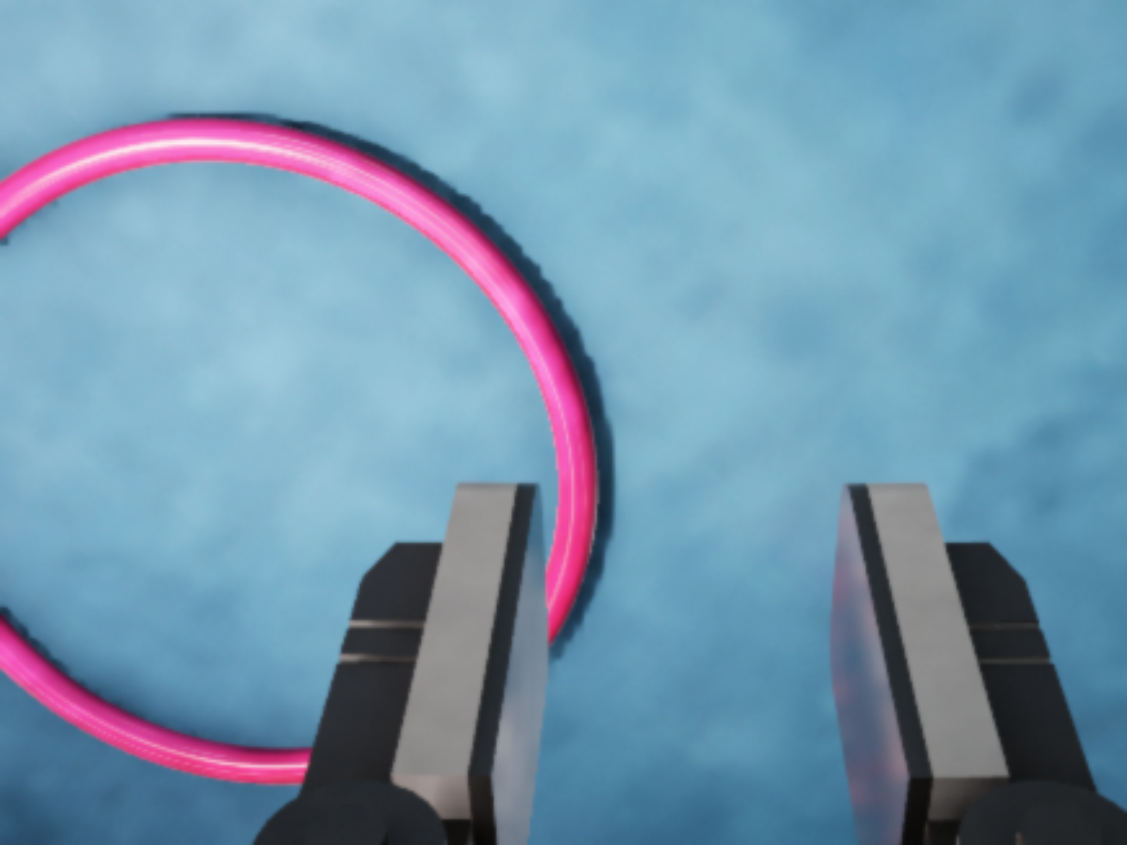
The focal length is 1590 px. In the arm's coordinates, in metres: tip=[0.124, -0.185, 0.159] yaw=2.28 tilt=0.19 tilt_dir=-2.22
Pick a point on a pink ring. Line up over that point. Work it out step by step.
Pink ring: pixel (469, 249)
Spot straight below the gripper: (709, 235)
Gap right in the image ≈ -0.036 m
Gap up in the image ≈ -0.001 m
Image right, in the arm's axes = (cos(yaw), sin(yaw)) = (cos(2.28), sin(2.28)) = (-0.651, 0.759)
Image up, in the arm's axes = (-sin(yaw), cos(yaw)) = (-0.759, -0.651)
Move = gap right × image right + gap up × image up = -0.036 × (-0.651, 0.759) + (-0.001) × (-0.759, -0.651) = (0.024, -0.027) m
Goal = tip + move = (0.124, -0.185) + (0.024, -0.027) = (0.148, -0.212) m
Distance to move = √(0.024² + (-0.027)²) = 0.036 m
Lined up already (within 0.02 m)? 0.036 ≥ 0.02, so no
